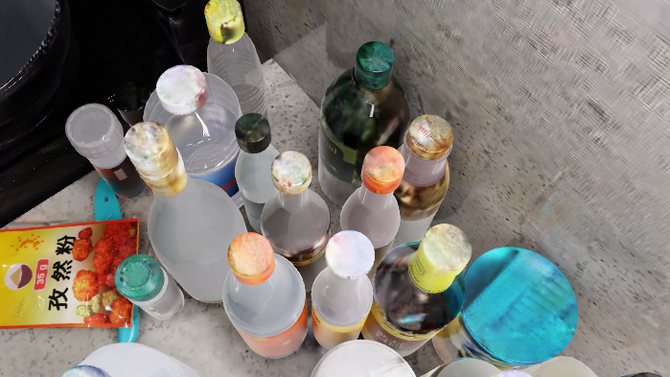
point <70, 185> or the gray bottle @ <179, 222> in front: the gray bottle @ <179, 222>
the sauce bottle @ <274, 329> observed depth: 44.0cm
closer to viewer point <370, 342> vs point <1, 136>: point <370, 342>
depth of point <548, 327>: 45.1cm
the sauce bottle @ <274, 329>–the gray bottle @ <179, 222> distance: 11.2cm
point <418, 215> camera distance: 51.9cm
